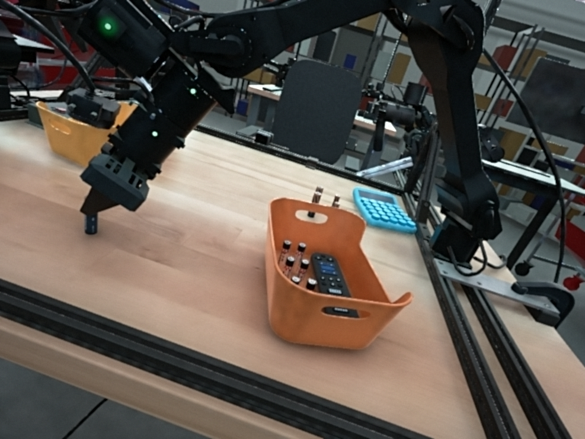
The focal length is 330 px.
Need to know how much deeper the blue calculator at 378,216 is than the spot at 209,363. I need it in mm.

The blue calculator at 378,216 is farther by 392mm.

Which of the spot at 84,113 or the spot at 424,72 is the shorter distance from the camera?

Pretty sure it's the spot at 84,113.

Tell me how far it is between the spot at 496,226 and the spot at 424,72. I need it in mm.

It's about 264mm.

